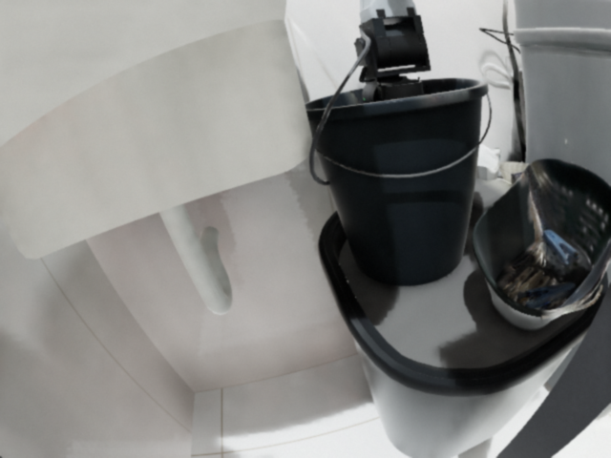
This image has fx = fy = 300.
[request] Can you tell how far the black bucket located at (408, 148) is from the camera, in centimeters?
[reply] 28.3
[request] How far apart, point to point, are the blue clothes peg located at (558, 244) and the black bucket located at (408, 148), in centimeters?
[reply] 30.9
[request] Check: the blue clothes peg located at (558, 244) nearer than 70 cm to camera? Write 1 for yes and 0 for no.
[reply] 1
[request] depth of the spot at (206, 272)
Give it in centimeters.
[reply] 46.5
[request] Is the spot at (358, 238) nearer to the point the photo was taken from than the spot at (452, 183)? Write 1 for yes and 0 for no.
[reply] 0
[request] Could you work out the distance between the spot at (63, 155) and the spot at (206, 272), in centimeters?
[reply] 28.6
